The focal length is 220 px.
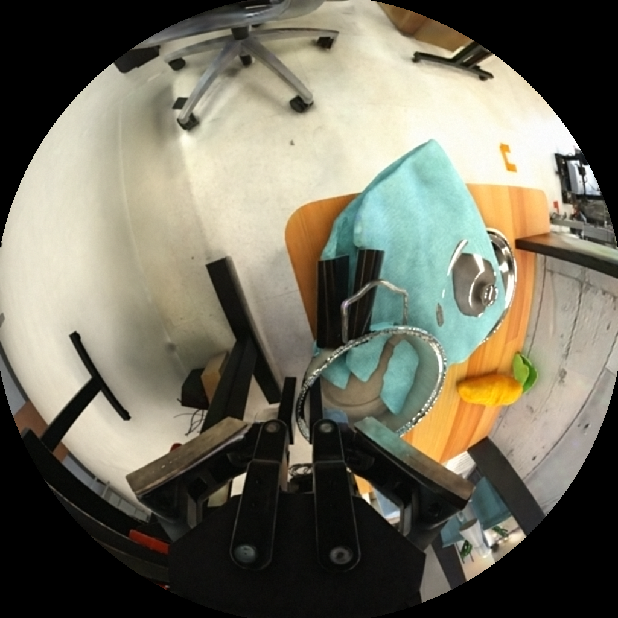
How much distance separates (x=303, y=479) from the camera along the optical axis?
1095mm

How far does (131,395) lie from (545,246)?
146.4cm

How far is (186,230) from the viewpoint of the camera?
61.4 centimetres

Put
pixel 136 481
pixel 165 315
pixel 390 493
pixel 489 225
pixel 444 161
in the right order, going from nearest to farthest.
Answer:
pixel 136 481
pixel 390 493
pixel 444 161
pixel 489 225
pixel 165 315

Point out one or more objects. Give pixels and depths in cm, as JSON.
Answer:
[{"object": "blue cloth", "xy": [403, 218], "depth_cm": 9.5}, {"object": "steel pot", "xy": [359, 408], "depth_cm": 15.2}, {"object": "metal pot lid", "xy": [481, 279], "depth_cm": 12.3}, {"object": "office chair", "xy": [306, 98], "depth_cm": 41.5}, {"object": "yellow carrot toy", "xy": [496, 388], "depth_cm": 15.4}]

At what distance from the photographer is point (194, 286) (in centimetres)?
68.2

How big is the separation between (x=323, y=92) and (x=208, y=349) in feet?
3.42

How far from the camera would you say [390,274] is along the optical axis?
11.1cm

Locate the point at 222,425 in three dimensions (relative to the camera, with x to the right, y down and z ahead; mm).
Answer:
(-38, 51, 80)

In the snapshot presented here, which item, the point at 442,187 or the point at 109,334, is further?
the point at 109,334

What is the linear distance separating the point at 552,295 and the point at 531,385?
110 mm

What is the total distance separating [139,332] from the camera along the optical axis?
0.72m

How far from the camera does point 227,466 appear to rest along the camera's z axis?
8.2cm

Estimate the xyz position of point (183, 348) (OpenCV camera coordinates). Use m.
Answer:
(-0.501, 0.158, 0.760)

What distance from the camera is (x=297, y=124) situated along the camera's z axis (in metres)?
0.52

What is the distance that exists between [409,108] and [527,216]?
2.577 ft

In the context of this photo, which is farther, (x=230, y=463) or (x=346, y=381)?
(x=346, y=381)

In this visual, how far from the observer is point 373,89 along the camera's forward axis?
474 millimetres
